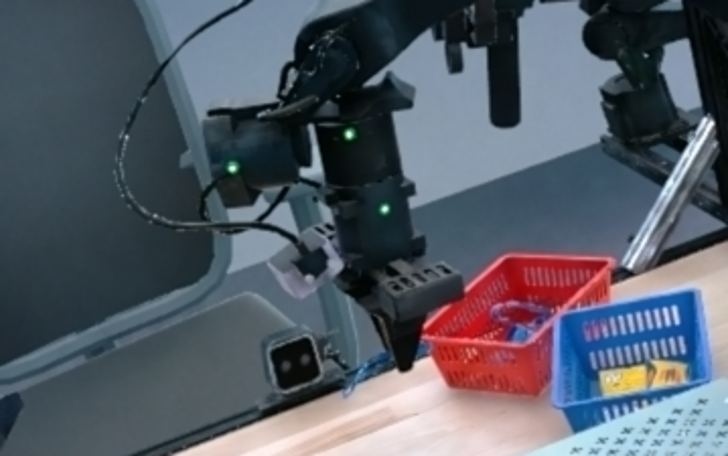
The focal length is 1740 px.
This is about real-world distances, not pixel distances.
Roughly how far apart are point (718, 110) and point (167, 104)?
1182mm

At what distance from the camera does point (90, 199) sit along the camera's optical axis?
8.269ft

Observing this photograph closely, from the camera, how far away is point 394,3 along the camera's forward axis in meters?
1.17

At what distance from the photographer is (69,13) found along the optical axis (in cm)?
250.0

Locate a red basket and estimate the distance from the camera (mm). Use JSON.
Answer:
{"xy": [526, 367], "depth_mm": 1363}

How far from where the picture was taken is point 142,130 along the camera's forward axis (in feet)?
8.31

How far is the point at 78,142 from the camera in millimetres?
2511

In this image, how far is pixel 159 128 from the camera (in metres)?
2.54

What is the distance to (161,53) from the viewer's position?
2518mm

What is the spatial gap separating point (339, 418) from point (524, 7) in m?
0.52

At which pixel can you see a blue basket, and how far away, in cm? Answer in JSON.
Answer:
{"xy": [574, 359], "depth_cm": 137.0}

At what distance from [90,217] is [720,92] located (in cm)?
124.0

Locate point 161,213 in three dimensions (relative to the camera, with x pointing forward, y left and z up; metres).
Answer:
(2.551, 0.297, 0.021)

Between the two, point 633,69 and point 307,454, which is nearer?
point 307,454

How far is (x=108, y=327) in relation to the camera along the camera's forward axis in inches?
101.04

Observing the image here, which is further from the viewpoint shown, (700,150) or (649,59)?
(649,59)

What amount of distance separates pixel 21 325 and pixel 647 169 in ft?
3.65

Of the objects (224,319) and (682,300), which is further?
(224,319)

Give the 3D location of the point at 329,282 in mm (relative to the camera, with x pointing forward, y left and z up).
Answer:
(2419, 48, -76)
